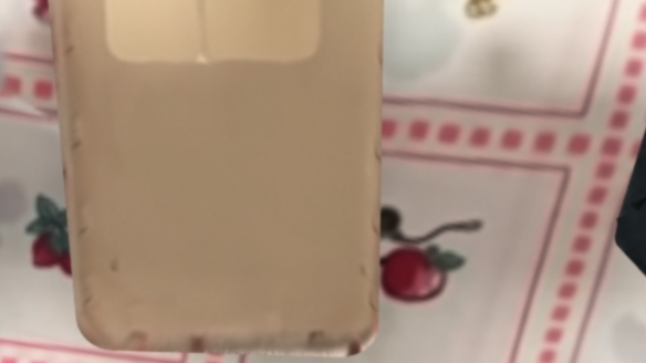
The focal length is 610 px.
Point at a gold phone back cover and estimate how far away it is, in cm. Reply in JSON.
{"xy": [258, 97], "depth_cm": 14.6}
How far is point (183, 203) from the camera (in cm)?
15.2
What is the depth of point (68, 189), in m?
0.148
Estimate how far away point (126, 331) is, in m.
0.159
